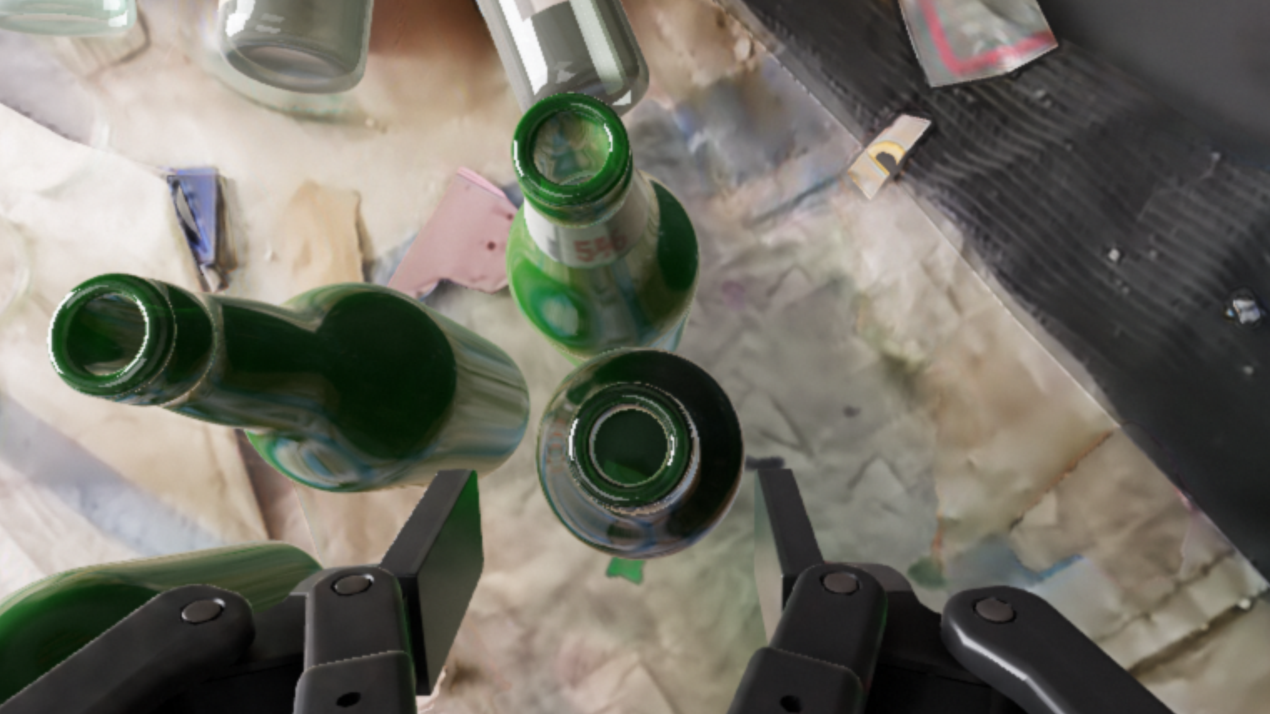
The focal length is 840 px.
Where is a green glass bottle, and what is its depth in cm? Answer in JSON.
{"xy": [571, 244], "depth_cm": 21.4}
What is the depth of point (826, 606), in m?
0.106
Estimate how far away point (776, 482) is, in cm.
14.8
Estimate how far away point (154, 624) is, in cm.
10.5
